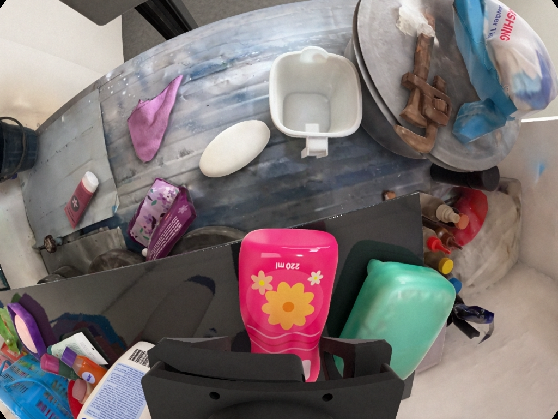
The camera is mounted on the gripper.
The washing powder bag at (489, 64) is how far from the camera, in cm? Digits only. 14.7
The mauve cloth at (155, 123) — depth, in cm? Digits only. 40.4
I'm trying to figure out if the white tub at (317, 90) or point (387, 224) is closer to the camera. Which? point (387, 224)
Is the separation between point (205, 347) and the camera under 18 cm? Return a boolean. true
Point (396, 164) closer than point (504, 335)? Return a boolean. false
